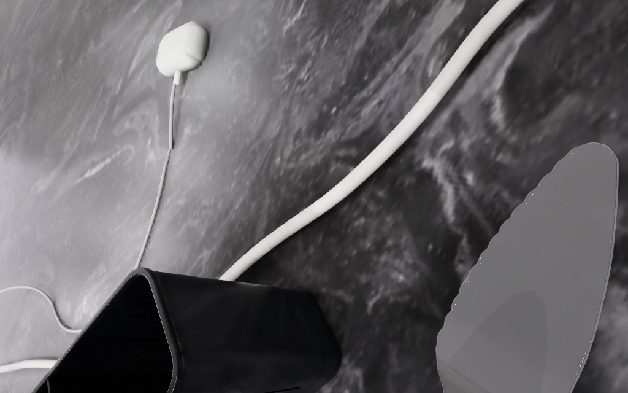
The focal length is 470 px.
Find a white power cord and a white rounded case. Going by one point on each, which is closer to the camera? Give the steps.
White power cord: at (381, 154), depth ≈ 24.6 cm
White rounded case: at (178, 49), depth ≈ 41.9 cm
Comparison: 24.6 < 41.9
Closer: white power cord
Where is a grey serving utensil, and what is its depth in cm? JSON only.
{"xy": [509, 307], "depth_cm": 20.8}
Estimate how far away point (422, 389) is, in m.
0.226
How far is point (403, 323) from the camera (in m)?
0.241
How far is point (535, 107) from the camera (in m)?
0.224
